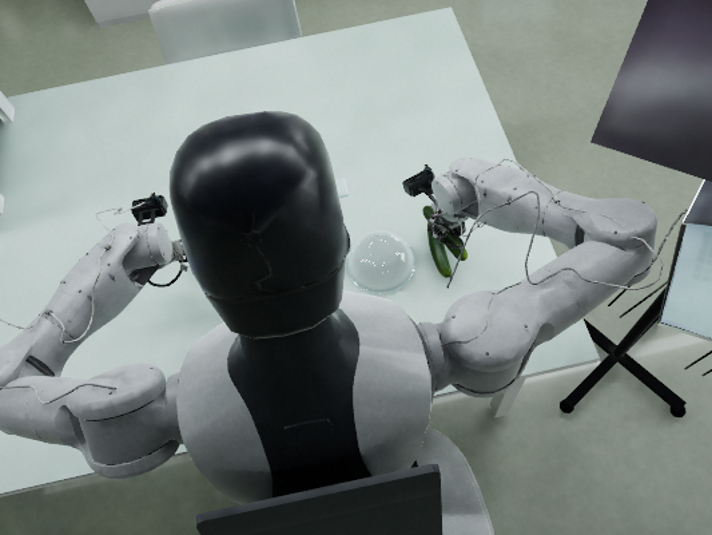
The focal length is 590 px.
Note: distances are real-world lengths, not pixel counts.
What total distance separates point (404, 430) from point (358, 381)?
0.099 metres

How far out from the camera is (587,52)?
274.0cm

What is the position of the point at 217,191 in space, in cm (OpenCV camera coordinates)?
(-11.2, -6.1, 47.8)

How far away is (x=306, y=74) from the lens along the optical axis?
1772mm

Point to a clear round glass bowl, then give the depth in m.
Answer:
(388,256), 1.365 m

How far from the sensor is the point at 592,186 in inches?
93.66

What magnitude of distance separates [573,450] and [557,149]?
1.253m

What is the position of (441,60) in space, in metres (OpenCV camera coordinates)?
(0.255, -0.614, 1.747)

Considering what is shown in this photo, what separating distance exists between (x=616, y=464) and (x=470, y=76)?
4.245 ft

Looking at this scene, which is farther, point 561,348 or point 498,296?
point 561,348

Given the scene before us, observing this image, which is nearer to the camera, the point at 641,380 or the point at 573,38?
the point at 641,380

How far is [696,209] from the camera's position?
115.9 centimetres

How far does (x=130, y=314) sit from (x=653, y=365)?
1.685m

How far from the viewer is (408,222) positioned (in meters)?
1.484

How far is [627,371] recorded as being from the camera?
2003 millimetres

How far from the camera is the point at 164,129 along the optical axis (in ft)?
5.634

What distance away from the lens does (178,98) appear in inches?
69.80

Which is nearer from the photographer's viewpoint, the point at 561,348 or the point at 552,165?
the point at 561,348
